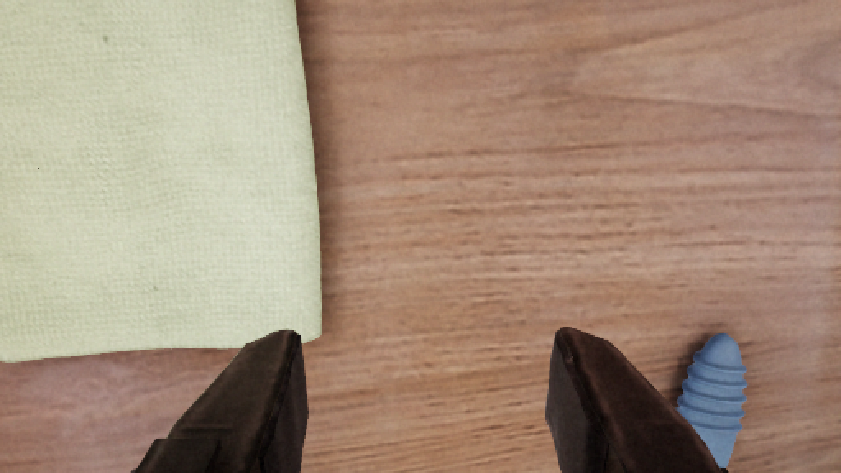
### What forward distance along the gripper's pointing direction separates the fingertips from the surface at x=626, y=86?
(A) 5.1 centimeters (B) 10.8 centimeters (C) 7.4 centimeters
(C)

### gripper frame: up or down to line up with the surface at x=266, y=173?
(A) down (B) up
(B)

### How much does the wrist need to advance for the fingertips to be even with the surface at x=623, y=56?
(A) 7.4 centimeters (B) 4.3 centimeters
(A)

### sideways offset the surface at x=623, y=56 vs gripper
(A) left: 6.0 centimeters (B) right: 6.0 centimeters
(B)

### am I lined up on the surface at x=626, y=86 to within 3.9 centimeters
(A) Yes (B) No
(B)

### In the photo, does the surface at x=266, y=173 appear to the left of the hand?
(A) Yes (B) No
(A)

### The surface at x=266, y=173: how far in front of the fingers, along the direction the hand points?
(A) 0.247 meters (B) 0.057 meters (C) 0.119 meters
(B)

